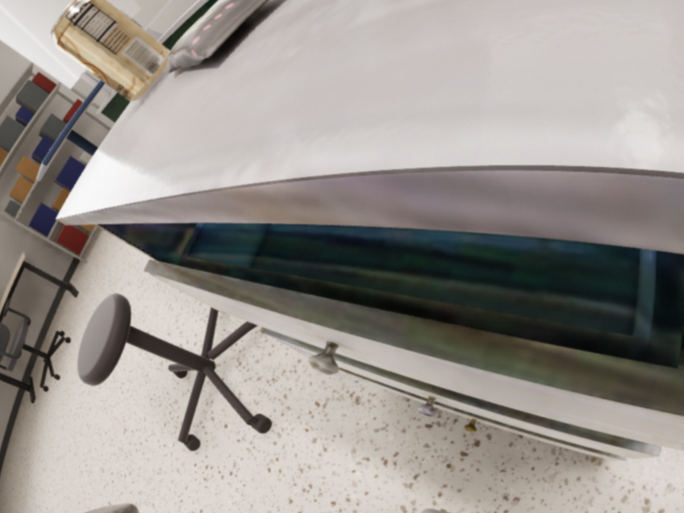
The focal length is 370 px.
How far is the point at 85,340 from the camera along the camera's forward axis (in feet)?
3.295

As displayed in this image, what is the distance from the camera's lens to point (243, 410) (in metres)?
1.037

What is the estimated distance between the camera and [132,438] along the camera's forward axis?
4.699 feet

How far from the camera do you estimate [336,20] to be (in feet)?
0.321

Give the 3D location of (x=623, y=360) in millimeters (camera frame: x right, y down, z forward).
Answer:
(121, 41, 123)

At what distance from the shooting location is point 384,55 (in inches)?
2.76

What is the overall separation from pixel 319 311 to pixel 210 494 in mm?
1197

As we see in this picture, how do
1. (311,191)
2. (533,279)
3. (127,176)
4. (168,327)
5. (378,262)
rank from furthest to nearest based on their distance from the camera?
(168,327), (378,262), (533,279), (127,176), (311,191)

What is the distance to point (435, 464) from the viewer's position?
29.73 inches

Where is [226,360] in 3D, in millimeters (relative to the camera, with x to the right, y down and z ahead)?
(-438, 398, 1332)

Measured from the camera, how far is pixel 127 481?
129.9 cm

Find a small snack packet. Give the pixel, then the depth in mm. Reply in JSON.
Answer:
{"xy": [194, 42], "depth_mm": 177}

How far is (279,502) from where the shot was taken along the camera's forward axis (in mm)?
899

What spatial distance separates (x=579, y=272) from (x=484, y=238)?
0.308ft

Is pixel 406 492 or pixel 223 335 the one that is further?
pixel 223 335

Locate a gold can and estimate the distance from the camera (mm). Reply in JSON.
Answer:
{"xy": [98, 20], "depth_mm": 232}

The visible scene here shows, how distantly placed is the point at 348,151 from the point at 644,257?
0.250 m

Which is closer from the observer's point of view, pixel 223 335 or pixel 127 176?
pixel 127 176

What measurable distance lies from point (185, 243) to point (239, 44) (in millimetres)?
369
